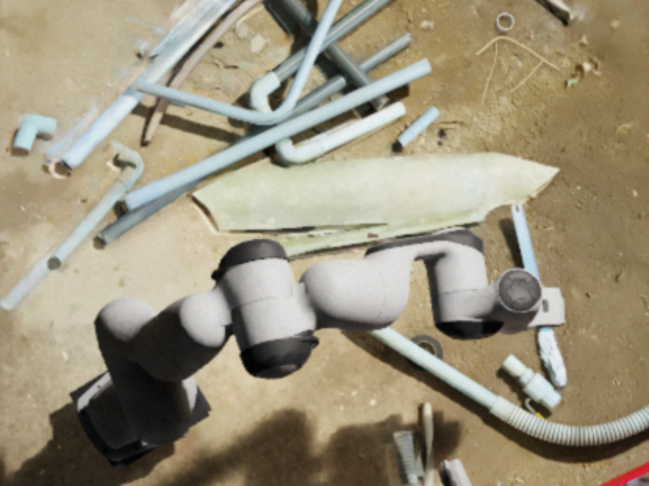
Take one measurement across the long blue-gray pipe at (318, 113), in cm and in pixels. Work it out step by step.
Physical span ≈ 64.2 cm
Edge pixels: (125, 203), (429, 63)
Span in pixels = √((429 - 125)² + (203 - 63)²) = 335 px
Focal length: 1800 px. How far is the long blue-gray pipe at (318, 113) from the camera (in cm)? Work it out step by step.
Distance from the camera = focal length · physical span / span in pixels = 1800 · 64.2 / 335 = 345.0 cm
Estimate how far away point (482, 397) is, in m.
3.350
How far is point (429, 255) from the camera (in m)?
2.898
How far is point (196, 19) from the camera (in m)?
3.480
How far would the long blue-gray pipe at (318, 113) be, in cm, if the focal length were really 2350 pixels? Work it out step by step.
Distance from the camera = focal length · physical span / span in pixels = 2350 · 64.2 / 335 = 450.4 cm
